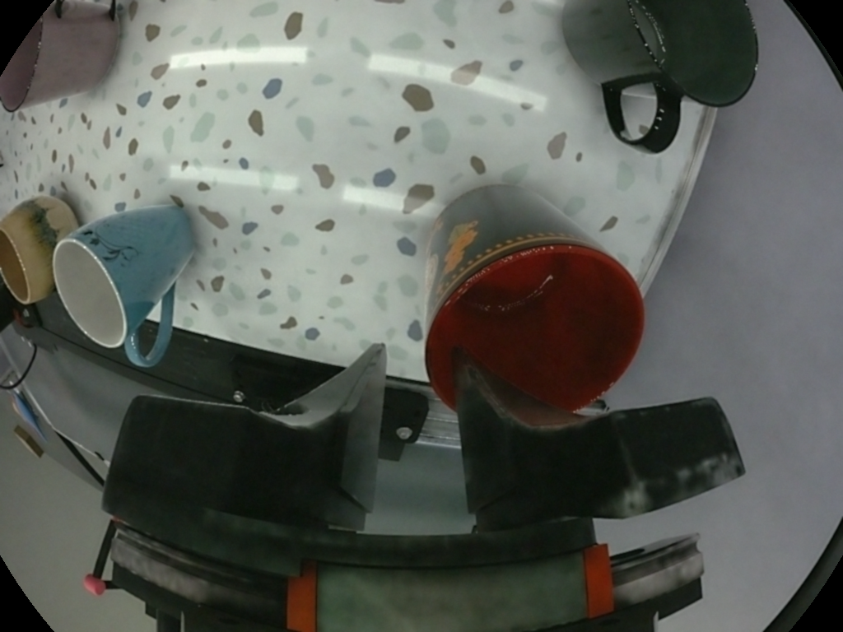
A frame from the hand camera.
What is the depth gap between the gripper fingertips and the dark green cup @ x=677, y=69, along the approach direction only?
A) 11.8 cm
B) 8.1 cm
A) 11.8 cm
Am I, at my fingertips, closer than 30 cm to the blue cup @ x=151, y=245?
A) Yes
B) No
A) Yes
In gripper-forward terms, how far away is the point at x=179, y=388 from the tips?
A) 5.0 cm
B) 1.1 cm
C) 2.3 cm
A) 5.0 cm
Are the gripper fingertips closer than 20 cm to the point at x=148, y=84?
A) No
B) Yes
A) No
